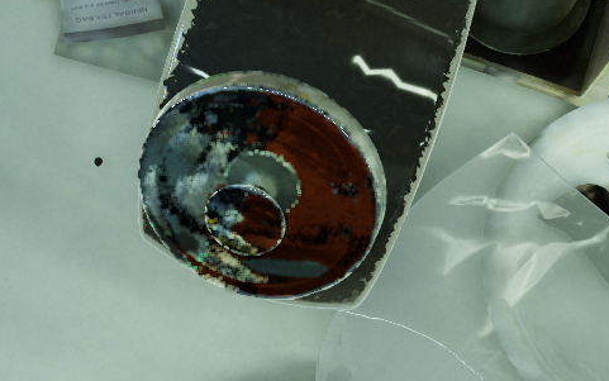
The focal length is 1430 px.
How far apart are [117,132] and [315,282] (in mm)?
211

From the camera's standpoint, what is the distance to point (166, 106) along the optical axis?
0.729m

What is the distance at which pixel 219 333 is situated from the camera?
2.850 ft

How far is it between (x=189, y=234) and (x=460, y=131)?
0.237 meters

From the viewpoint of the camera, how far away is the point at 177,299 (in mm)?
872

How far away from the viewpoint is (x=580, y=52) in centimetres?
92.1

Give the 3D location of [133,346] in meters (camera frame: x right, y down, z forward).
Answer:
(-0.104, 0.095, 0.862)

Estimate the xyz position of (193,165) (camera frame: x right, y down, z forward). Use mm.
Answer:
(-57, -13, 728)

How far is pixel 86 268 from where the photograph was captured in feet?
2.864

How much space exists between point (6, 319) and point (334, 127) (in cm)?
27.6

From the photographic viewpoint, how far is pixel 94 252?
876mm

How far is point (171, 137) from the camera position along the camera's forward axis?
2.375 feet

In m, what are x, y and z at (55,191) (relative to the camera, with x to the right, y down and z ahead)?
(-0.156, 0.001, 0.885)

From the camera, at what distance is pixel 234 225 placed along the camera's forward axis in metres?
0.712

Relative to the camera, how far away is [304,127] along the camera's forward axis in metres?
0.703

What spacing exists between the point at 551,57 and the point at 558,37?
0.024 m

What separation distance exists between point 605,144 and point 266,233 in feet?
0.969
